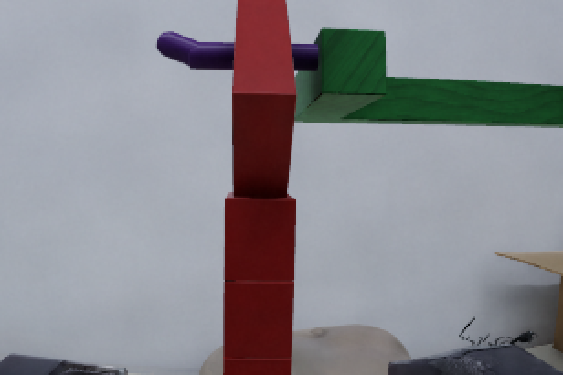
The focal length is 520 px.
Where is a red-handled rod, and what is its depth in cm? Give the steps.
Position in the image: (260, 330)
Opposite edges: (223, 331), (292, 333)
Apparent span = sqrt((292 - 223)**2 + (333 - 331)**2) = 69 px
Physical span ~ 1.4 cm
Distance from the camera = focal length * physical span / apparent span = 520 * 1.4 / 69 = 10.6 cm
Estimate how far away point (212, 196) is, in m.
0.655
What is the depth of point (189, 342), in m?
0.642
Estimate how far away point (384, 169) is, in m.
0.672
